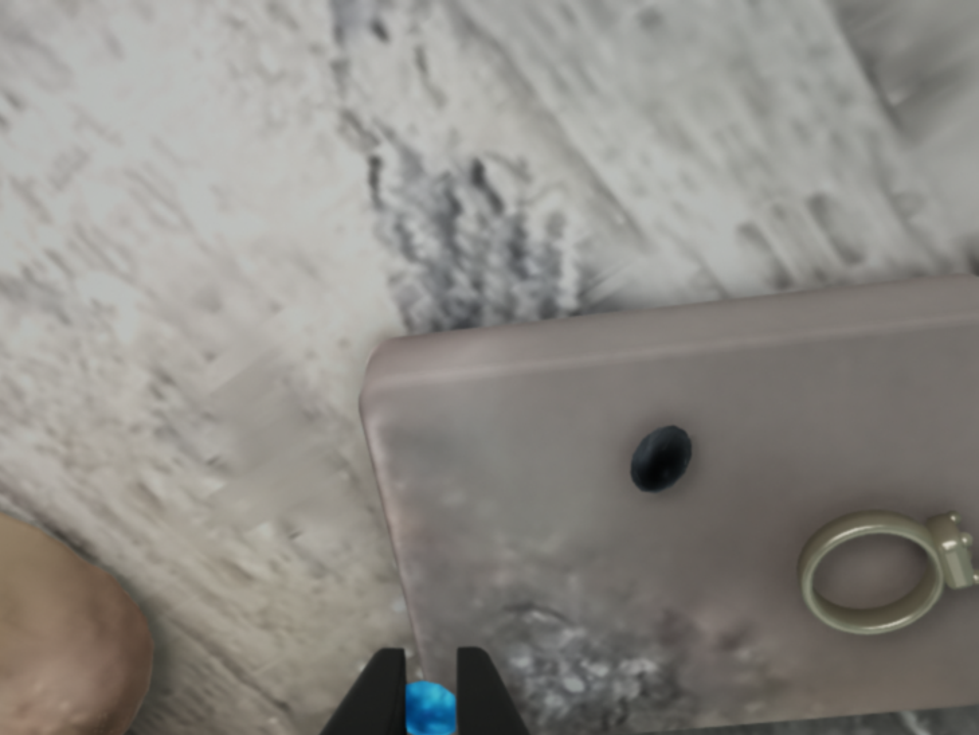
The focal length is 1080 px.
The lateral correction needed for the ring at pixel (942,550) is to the right.
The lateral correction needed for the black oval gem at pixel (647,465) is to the right.
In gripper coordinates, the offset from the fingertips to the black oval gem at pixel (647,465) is 3 cm right, 2 cm up and 2 cm forward.
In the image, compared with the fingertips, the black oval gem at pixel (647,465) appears higher.
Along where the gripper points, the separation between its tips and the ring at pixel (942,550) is 1 cm.
